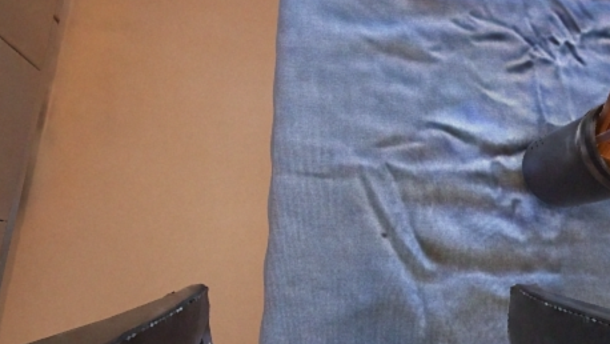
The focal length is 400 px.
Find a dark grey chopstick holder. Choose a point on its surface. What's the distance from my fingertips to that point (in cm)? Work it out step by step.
Where the fingertips would meet: at (359, 313), depth: about 8.6 cm
Dark grey chopstick holder: at (568, 164), depth: about 35.1 cm
Forward = object depth - fingertip depth = 35.1 - 8.6 = 26.5 cm
Right of the fingertips: about 21.0 cm
Down from the fingertips: about -2.1 cm
Total distance = sqrt(forward^2 + right^2 + down^2) = sqrt(26.5^2 + 21.0^2 + (-2.1)^2) = 33.9 cm
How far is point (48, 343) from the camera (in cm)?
4.7
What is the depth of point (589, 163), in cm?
32.8
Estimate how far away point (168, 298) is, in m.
0.07
